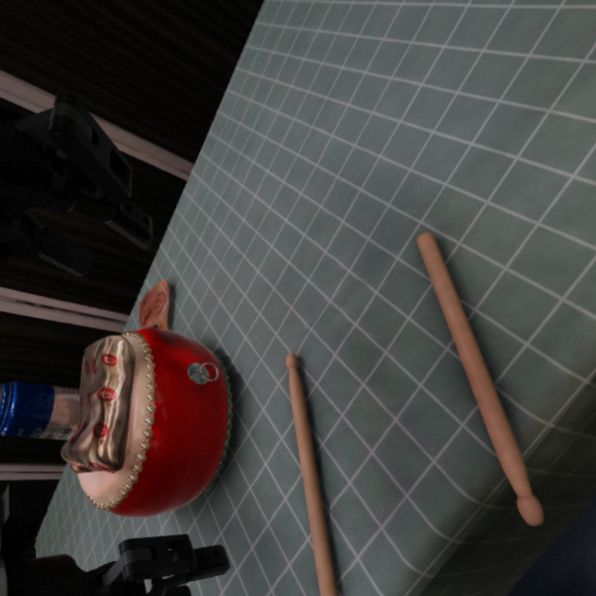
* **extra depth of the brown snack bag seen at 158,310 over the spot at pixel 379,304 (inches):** 12.7
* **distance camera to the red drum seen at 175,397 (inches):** 19.5
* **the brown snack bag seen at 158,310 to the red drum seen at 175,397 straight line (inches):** 11.8
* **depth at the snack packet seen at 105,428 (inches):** 18.4
